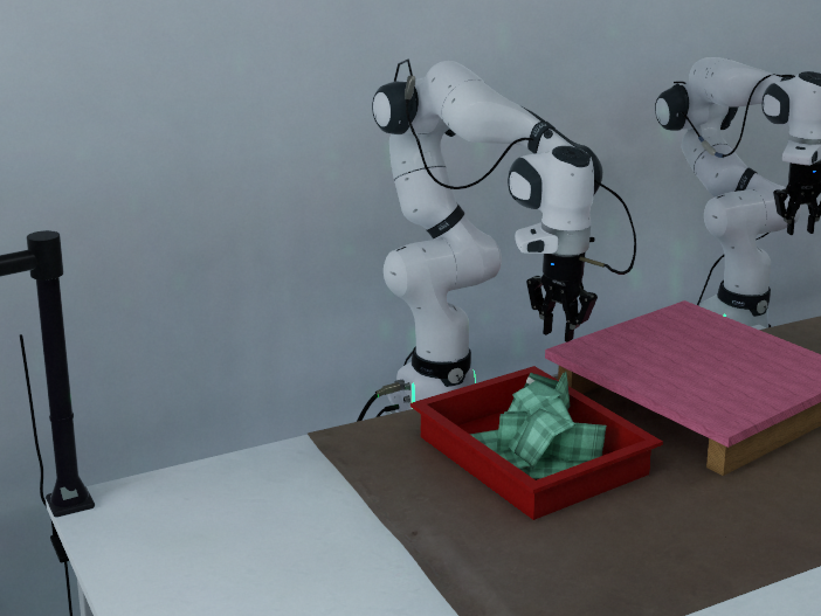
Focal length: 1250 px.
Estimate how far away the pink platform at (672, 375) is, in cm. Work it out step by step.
Actual size ≈ 51.1 cm
Edge pixels: (577, 337), (811, 430)
Size in pixels = sqrt((811 - 577)^2 + (430 - 337)^2) = 252 px
Distance = focal length * actual size / size in pixels = 1250 * 51.1 / 252 = 253.5 cm
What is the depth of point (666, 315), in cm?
273.4
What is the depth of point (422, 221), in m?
2.541
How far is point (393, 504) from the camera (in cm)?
212.8
